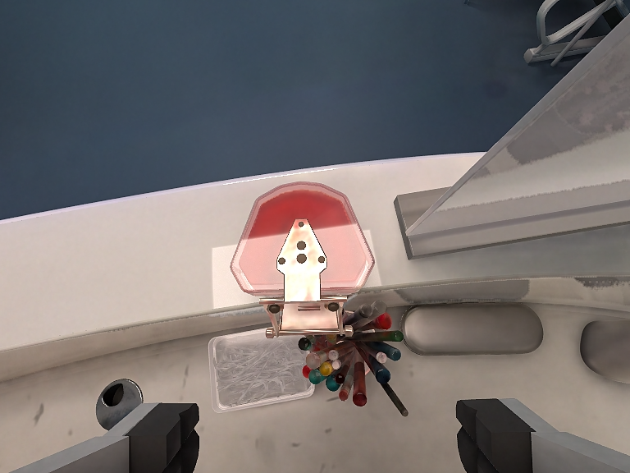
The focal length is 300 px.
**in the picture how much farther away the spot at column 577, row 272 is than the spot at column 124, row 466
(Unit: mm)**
153 mm.

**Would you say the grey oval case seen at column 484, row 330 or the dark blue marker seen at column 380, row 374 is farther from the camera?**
The grey oval case.

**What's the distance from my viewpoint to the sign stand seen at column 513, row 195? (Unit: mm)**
157 mm.

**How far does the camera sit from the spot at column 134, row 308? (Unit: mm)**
221 mm.

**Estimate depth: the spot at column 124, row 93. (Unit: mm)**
1482 mm.

